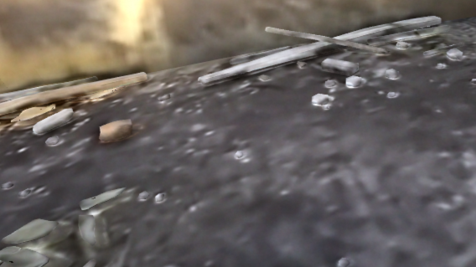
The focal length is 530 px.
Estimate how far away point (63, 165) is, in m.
0.33
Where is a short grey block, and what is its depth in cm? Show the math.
Pixel: (334, 64)
Endpoints: (321, 63), (358, 69)
Apparent size = √((358 - 321)² + (69 - 63)²) = 37 px
True size ≈ 3.0 cm
Depth = focal length × true size / apparent size = 530 × 3.0 / 37 = 43.0 cm
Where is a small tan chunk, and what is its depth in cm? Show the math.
Pixel: (109, 129)
Endpoints: (100, 132), (132, 127)
Apparent size = √((132 - 100)² + (132 - 127)²) = 32 px
True size ≈ 2.0 cm
Depth = focal length × true size / apparent size = 530 × 2.0 / 32 = 33.1 cm
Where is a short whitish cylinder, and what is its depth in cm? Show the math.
Pixel: (64, 118)
Endpoints: (33, 130), (73, 112)
Apparent size = √((73 - 33)² + (130 - 112)²) = 44 px
True size ≈ 3.0 cm
Depth = focal length × true size / apparent size = 530 × 3.0 / 44 = 36.1 cm
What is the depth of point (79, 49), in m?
0.44
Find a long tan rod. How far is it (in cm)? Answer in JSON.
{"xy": [45, 96], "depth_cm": 41.9}
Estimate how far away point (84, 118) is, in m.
0.39
